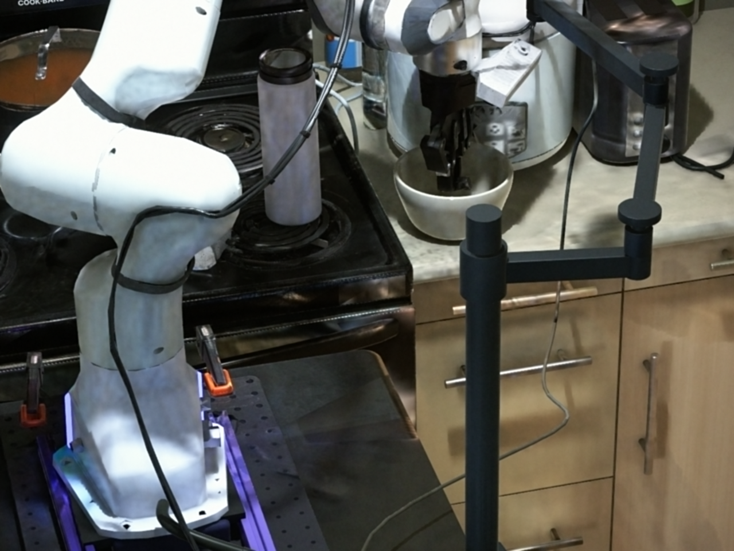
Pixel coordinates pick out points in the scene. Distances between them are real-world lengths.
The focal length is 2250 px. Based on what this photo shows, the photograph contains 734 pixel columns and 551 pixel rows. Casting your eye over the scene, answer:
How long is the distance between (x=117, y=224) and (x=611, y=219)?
36.28 inches

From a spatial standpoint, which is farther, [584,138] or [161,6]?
[584,138]

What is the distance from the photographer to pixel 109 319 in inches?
87.41

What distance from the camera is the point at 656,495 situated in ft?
10.520

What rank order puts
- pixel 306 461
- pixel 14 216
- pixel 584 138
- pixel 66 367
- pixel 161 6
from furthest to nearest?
pixel 584 138, pixel 14 216, pixel 66 367, pixel 306 461, pixel 161 6

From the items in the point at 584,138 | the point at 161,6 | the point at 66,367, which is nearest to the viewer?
the point at 161,6

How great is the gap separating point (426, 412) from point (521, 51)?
518 mm

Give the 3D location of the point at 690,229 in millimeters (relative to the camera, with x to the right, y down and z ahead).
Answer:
(423, -60, 2940)

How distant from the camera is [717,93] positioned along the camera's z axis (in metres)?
3.247

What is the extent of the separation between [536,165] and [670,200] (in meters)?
0.199

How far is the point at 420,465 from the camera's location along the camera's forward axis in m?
2.493

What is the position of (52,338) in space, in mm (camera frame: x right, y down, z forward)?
(-375, 75, 2686)

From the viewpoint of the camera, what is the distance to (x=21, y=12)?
3.059 m

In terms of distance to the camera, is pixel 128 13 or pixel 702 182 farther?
pixel 702 182

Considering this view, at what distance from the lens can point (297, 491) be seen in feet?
7.973

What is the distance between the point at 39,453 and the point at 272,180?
0.489 m

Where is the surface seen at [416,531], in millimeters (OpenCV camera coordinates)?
(52, 272, 2394)

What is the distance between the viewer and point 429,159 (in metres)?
2.858

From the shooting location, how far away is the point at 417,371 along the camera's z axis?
299.2 centimetres

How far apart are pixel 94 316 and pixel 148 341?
0.061 meters

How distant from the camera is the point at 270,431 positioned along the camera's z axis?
8.277ft

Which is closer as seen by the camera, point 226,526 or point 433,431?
point 226,526

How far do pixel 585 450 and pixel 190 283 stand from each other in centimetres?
68.1
